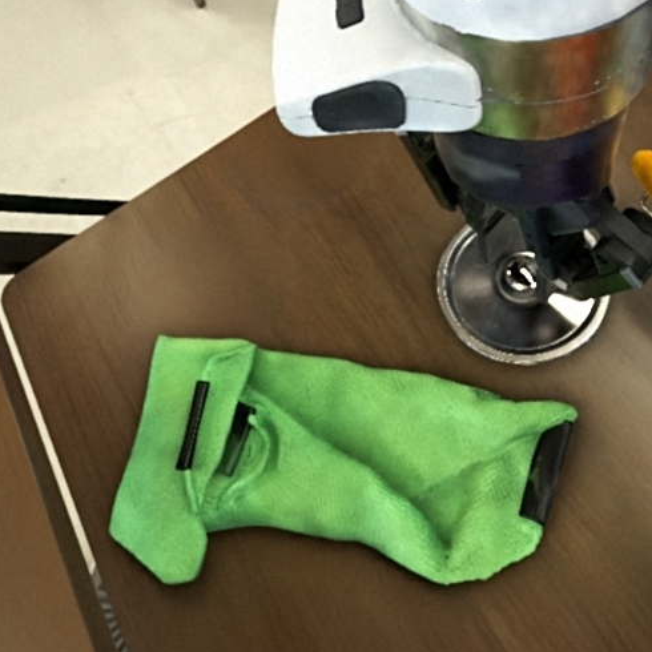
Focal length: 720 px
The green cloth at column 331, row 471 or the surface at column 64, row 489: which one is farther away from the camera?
The surface at column 64, row 489.
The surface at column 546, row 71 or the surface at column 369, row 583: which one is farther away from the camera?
The surface at column 369, row 583.
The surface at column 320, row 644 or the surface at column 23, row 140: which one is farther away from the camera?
The surface at column 23, row 140.
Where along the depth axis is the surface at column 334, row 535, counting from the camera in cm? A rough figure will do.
About 38 cm.
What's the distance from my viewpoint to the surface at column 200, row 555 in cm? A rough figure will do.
About 39 cm.
